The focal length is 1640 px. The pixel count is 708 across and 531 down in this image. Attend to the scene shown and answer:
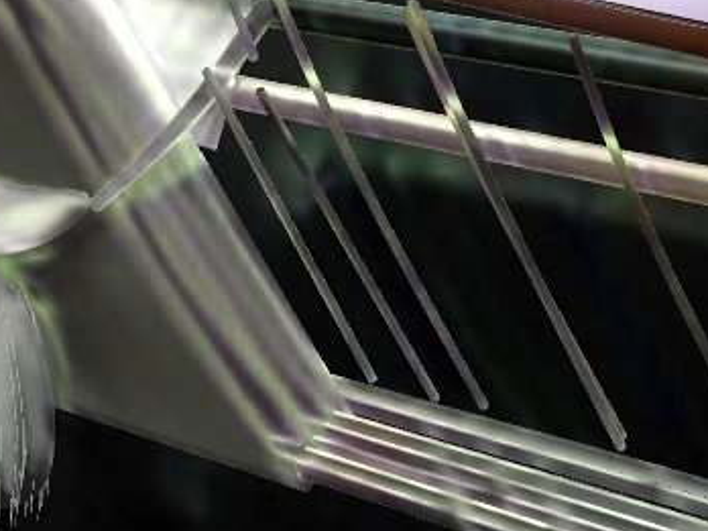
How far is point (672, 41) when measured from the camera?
42.8 centimetres

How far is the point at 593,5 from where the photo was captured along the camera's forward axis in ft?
1.431

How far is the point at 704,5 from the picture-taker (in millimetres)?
433

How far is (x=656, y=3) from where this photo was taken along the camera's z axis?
17.16 inches

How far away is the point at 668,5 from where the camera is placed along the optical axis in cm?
43.5

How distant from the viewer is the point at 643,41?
43.3cm
